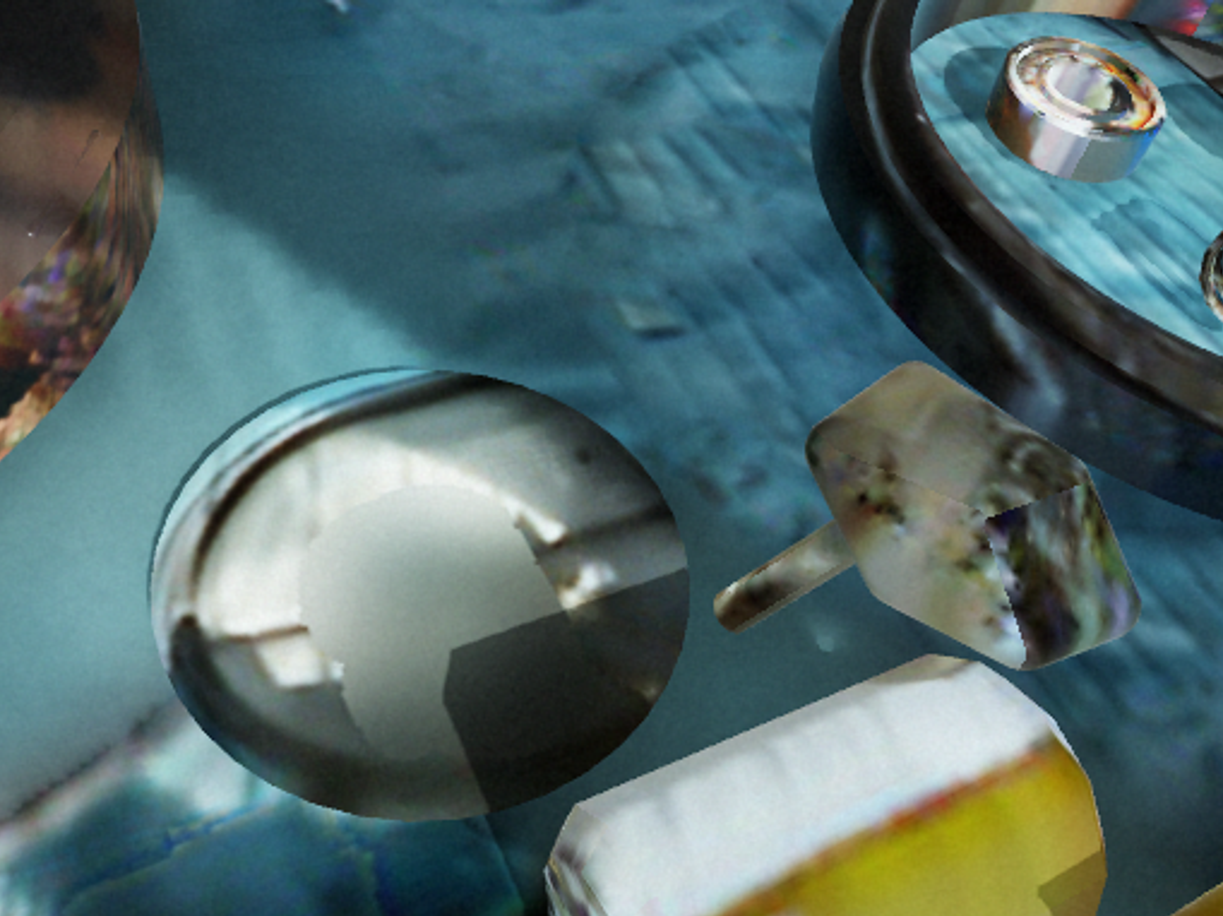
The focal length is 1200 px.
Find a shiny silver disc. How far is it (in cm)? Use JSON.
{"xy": [464, 609], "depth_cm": 15.2}
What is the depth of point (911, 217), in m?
0.191
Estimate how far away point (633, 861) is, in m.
0.104
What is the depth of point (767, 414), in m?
0.186
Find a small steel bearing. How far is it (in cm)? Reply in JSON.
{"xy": [1096, 131], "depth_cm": 22.6}
